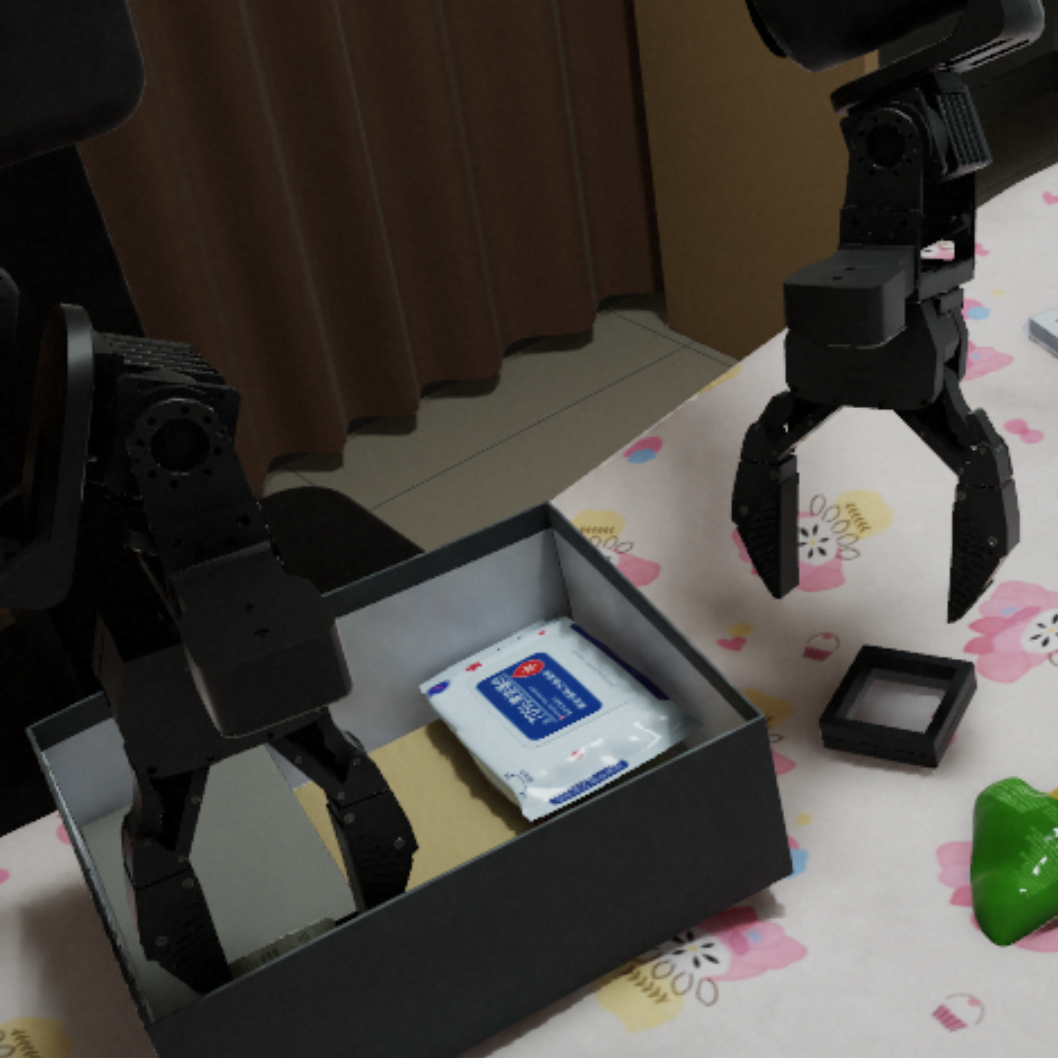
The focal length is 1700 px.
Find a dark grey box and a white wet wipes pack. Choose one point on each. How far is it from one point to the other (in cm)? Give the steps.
Dark grey box: at (318, 1007), depth ≈ 73.2 cm
White wet wipes pack: at (581, 712), depth ≈ 89.2 cm
Offset across the image ≈ 15.3 cm
Depth offset = 89.2 − 73.2 = 16.0 cm
Distance = √(offset across the image² + depth offset²) = √(15.3² + 16.0²) = 22.1 cm
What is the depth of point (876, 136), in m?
0.81
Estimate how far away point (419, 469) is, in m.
2.38
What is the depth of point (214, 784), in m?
0.91
